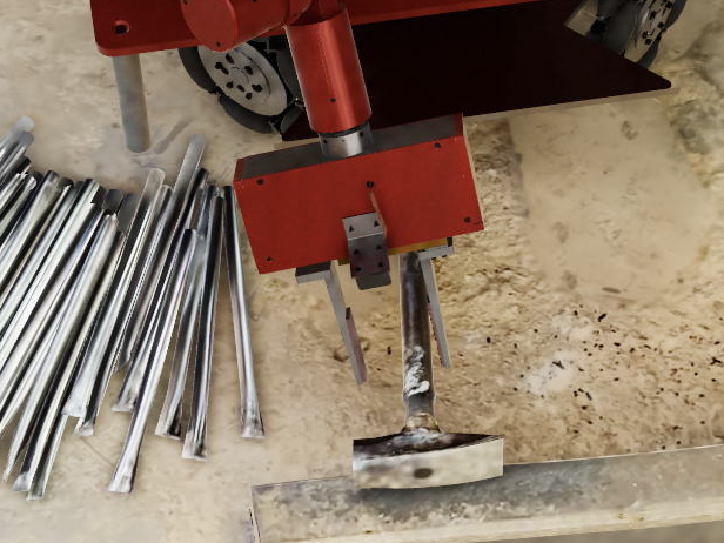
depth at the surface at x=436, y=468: 1.37 metres
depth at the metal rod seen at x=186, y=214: 1.62 metres
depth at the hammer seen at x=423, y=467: 1.37 metres
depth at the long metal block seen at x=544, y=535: 1.40 metres
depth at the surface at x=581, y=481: 1.40 metres
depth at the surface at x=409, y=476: 1.37 metres
